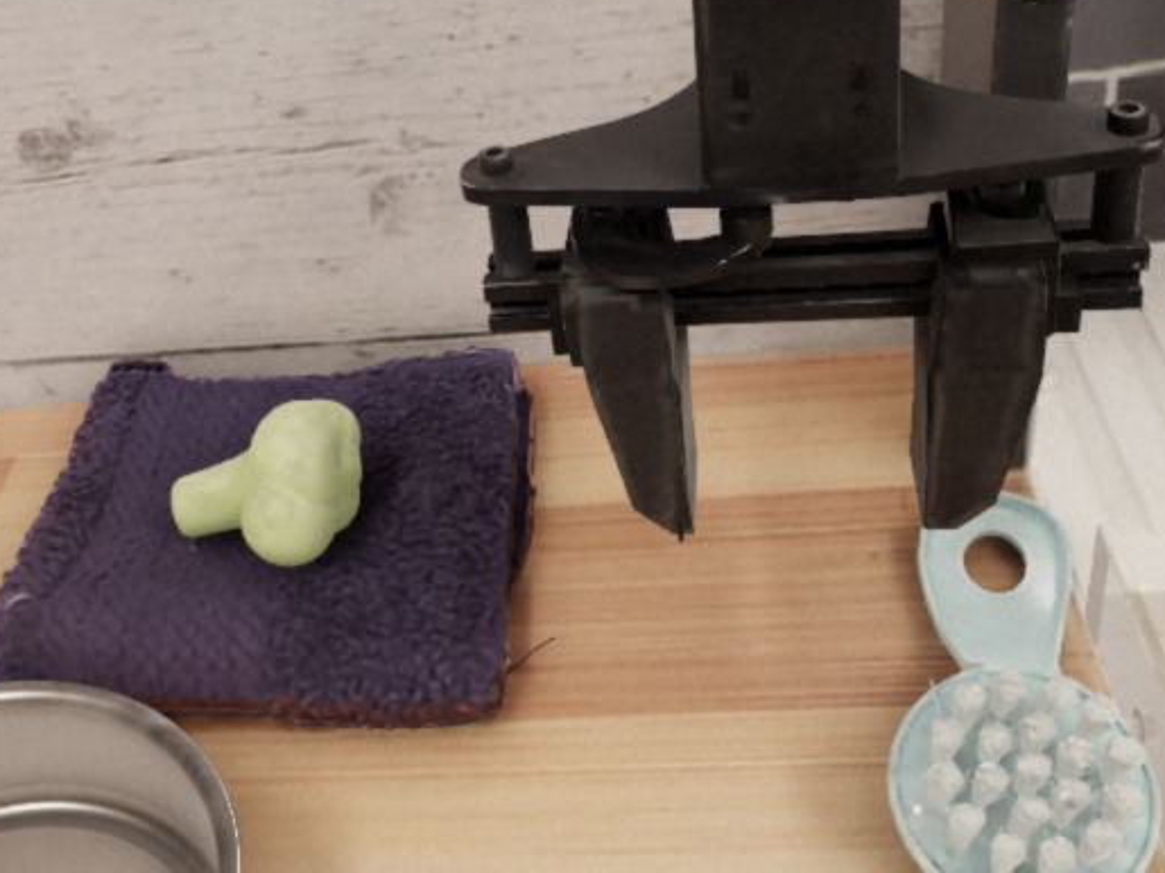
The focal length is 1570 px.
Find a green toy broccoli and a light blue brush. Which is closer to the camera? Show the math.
Green toy broccoli: pixel (292, 478), depth ~ 31.5 cm
Light blue brush: pixel (985, 733), depth ~ 24.2 cm
Compare the depths: 24.2 < 31.5
Closer: light blue brush
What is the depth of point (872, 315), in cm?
24.3
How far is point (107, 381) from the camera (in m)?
0.390
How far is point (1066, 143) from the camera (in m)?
0.222
